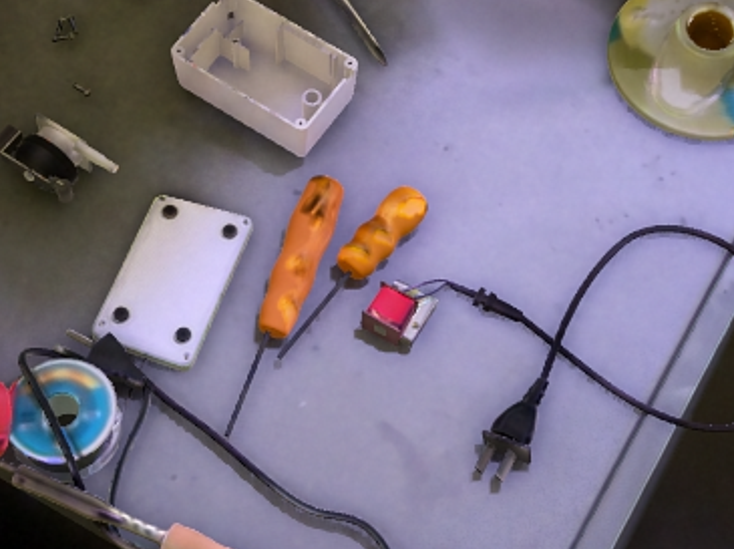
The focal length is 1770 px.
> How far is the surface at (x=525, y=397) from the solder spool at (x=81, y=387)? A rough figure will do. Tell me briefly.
The distance of the surface at (x=525, y=397) from the solder spool at (x=81, y=387) is about 23 cm.
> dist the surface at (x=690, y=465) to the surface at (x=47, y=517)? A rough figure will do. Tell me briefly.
From the surface at (x=690, y=465) to the surface at (x=47, y=517) it is 94 cm.
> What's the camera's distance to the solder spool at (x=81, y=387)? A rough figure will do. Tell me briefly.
The solder spool at (x=81, y=387) is at a depth of 91 cm.
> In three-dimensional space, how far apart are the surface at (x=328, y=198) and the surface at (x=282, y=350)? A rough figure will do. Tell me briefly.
Measured in 3D, the distance from the surface at (x=328, y=198) to the surface at (x=282, y=350) is 9 cm.
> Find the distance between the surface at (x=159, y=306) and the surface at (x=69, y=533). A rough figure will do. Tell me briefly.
Going straight from the surface at (x=159, y=306) to the surface at (x=69, y=533) covers 15 cm.
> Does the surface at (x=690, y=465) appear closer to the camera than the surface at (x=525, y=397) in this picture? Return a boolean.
false
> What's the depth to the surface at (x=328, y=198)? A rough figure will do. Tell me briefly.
The surface at (x=328, y=198) appears at a camera distance of 97 cm.
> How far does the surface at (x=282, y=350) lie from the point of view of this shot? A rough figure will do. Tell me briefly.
In camera coordinates, the surface at (x=282, y=350) has a depth of 95 cm.
